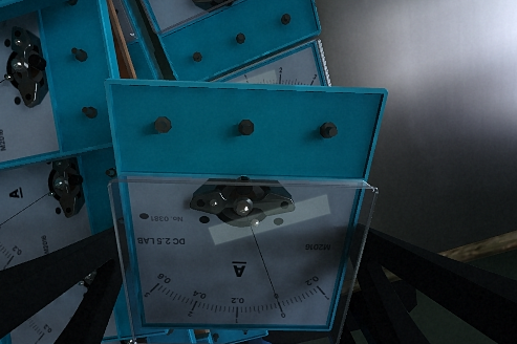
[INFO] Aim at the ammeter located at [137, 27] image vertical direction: up
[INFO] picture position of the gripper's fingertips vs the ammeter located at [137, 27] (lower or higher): lower
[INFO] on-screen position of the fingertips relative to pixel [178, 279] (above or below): above
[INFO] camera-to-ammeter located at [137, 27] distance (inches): 6
